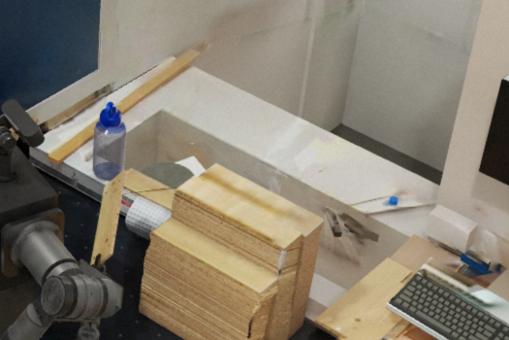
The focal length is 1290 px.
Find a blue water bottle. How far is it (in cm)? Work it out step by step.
Pixel: (113, 138)
Opposite edges: (93, 150), (124, 151)
Size in pixels = √((124 − 93)² + (151 − 150)²) = 31 px
Actual size ≈ 10.0 cm
Distance = focal length × actual size ÷ size in pixels = 1290 × 10.0 ÷ 31 = 416.1 cm
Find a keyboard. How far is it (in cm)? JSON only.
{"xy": [470, 323], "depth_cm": 356.1}
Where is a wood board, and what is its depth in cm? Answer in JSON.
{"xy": [112, 200], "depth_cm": 378.0}
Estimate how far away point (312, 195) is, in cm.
427.1
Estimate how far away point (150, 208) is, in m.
4.056
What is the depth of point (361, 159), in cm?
441.9
